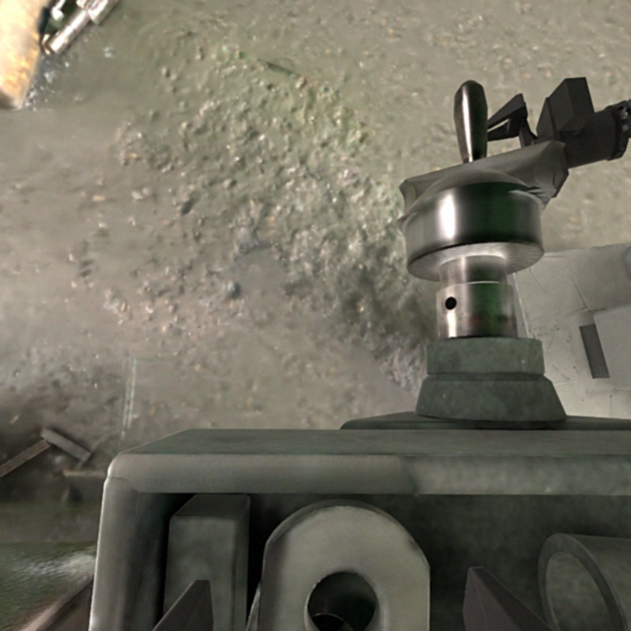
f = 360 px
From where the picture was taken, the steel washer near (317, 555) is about 8.7 cm away.
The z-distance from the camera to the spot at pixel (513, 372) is 13.9 cm.
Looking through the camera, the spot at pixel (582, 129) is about 42.3 cm away.
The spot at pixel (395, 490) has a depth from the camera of 8.4 cm.
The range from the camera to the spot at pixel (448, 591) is 11.0 cm.
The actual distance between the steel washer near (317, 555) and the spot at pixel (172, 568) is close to 3.8 cm.
